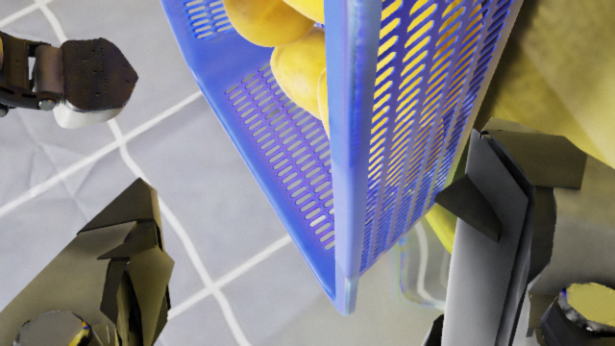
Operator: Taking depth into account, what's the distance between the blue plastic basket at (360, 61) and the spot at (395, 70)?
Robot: 5.4 centimetres.
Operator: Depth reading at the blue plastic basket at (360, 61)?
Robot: 12.5 centimetres.
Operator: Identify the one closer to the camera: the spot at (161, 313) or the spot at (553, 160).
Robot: The spot at (553, 160).
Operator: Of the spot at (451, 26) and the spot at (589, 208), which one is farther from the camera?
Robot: The spot at (451, 26).
